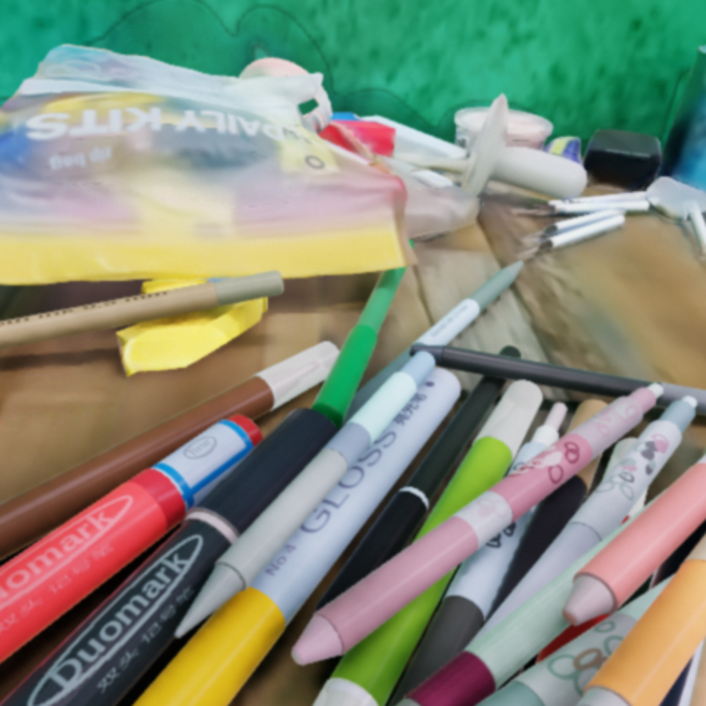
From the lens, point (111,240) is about 252 mm away.
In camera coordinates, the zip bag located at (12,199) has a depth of 248 mm.
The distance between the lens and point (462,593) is 152 mm.
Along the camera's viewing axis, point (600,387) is 227 mm out.
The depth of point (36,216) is 245 mm.
